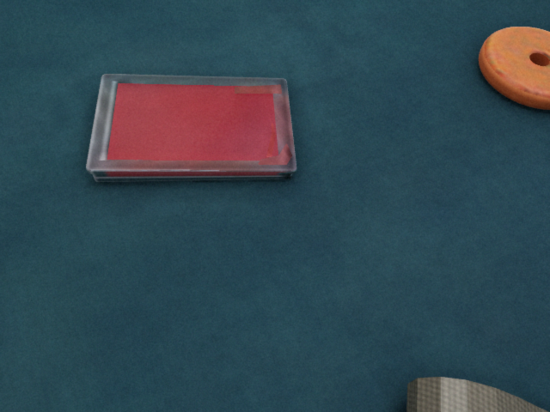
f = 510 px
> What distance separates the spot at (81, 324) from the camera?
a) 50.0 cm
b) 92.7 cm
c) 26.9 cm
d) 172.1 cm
c
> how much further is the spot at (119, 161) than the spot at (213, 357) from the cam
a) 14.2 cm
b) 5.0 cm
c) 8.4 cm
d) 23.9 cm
b
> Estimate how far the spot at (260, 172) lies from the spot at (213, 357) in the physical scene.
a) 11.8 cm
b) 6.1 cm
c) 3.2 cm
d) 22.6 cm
a
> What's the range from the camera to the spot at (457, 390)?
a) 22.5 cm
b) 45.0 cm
a
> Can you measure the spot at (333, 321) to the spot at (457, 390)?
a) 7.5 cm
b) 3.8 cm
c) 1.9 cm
a
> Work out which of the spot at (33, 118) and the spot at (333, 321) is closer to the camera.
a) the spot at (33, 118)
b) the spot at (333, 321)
b
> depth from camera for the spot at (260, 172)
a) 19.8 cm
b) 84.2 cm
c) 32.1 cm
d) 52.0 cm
c
